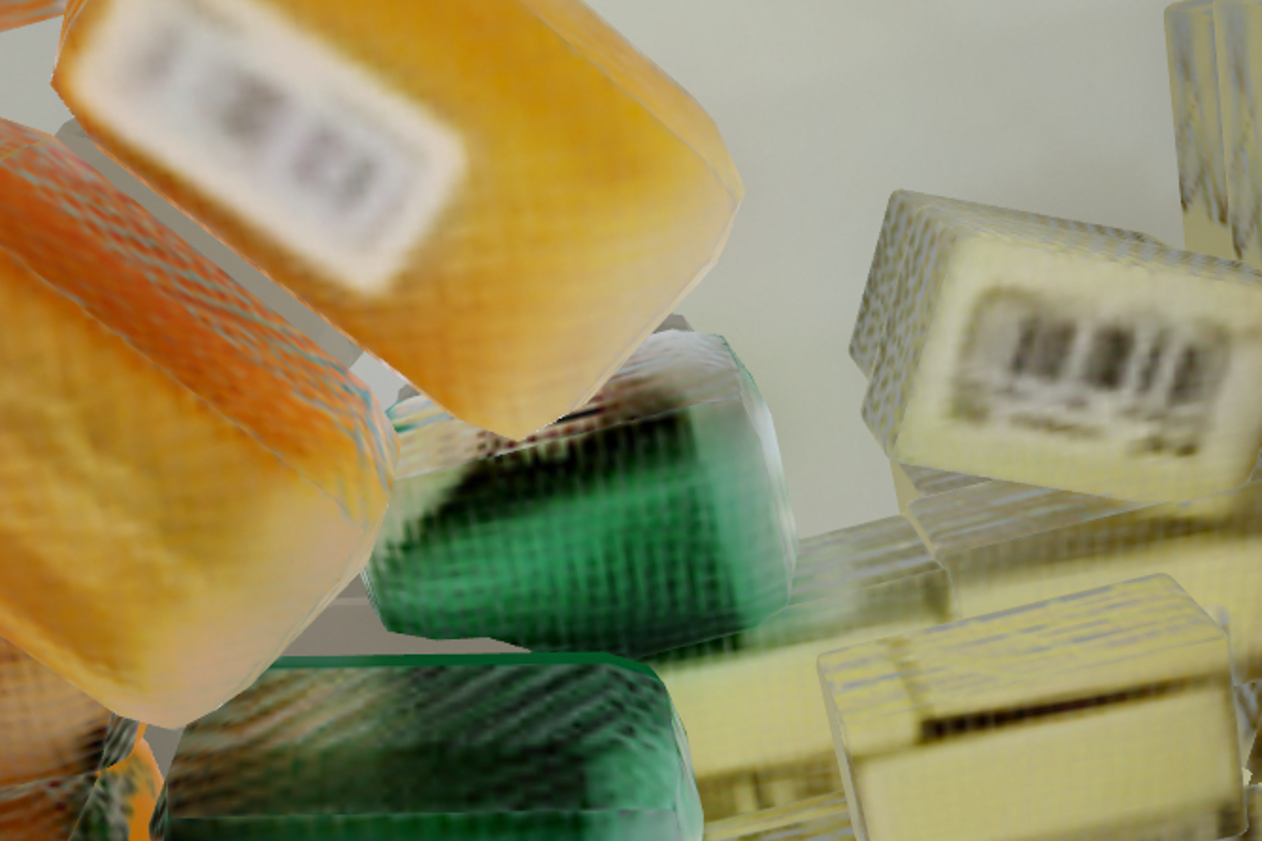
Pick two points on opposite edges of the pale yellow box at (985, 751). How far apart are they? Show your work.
Physical size: about 3.2 cm
Endpoints: (843, 784), (1233, 696)
Size in the image = sqrt((1233 - 843)^2 + (784 - 696)^2) = 400 px
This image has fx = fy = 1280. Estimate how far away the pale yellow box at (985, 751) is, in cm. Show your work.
Depth = focal length * physical size / size in the image = 1280 * 3.2 / 400 = 10.2 cm
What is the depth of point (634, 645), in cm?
11.0
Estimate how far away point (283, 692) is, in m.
0.091
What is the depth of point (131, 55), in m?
0.066
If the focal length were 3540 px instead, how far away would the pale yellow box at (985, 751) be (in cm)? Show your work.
Depth = focal length * physical size / size in the image = 3540 * 3.2 / 400 = 28.3 cm
